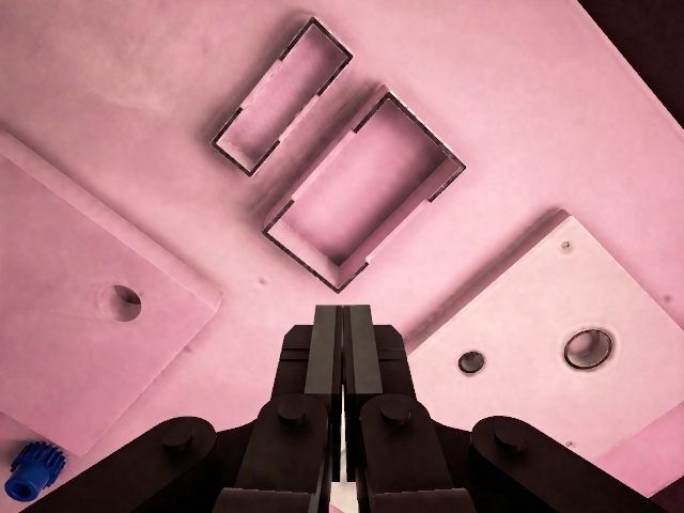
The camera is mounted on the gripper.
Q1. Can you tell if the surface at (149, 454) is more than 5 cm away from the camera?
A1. yes

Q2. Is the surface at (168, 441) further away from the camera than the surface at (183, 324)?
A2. no

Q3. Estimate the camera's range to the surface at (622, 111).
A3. 18.6 cm

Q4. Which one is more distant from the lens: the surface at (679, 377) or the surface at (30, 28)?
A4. the surface at (679, 377)

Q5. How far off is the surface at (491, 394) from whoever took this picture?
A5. 22.7 cm

